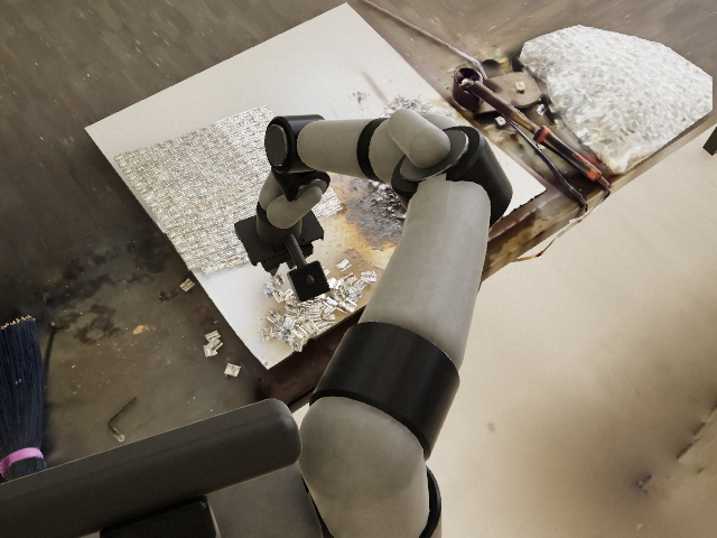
How far into the scene is the thin cable near (592, 211), counting from the camera?
A: 1.30 m
B: 0.70 m
A: 1.30 m

Find the distance between the silver crinkled octagon near (634, 119) and the white stained board near (310, 55).
A: 0.31 m
B: 0.96 m
C: 0.17 m
D: 0.54 m
D: 0.54 m

i need the depth for the white stained board near (310, 55)
A: 1.39 m
B: 0.64 m
C: 3.02 m
A: 1.39 m

Camera-to-point (419, 145) range?
A: 0.67 m
B: 0.18 m
C: 0.35 m
A: 0.67 m

